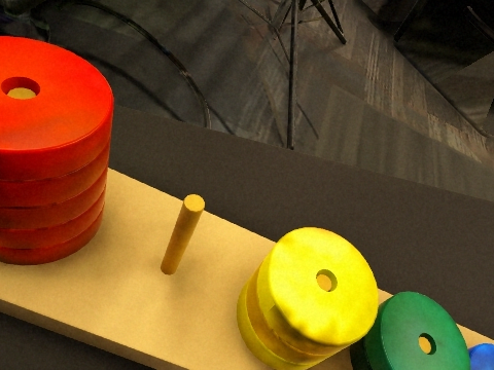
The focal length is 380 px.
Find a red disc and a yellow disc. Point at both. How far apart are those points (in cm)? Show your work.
Red disc: at (31, 236), depth: about 9.7 cm
Yellow disc: at (312, 250), depth: about 11.5 cm
Offset in the image plane: about 7.2 cm
Depth offset = 11.5 - 9.7 = 1.8 cm
Distance = sqrt(offset in the image plane^2 + depth offset^2) = sqrt(7.2^2 + 1.8^2) = 7.4 cm
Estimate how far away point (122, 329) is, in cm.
11.0
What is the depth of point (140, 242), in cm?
12.7
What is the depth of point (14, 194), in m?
0.083
